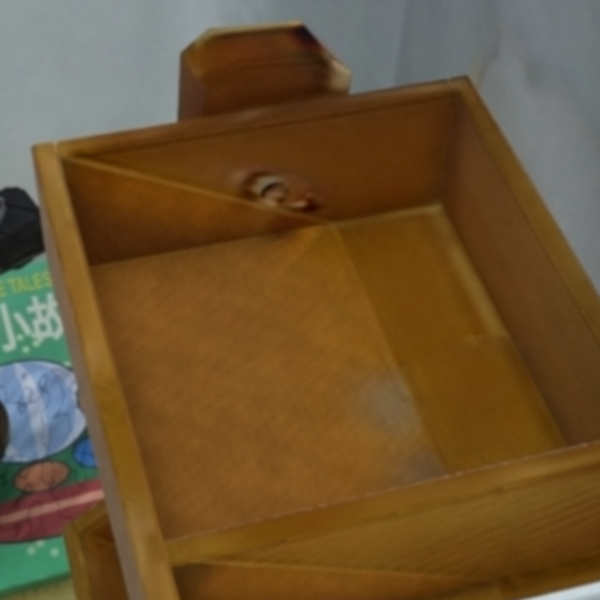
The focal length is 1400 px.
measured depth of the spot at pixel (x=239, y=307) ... 412 millimeters
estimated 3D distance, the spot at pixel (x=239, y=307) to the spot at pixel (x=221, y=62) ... 71 millimeters
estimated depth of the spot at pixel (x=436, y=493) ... 320 millimeters
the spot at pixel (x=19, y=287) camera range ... 867 millimeters
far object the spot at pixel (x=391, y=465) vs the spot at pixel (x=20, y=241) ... The spot at pixel (x=20, y=241)
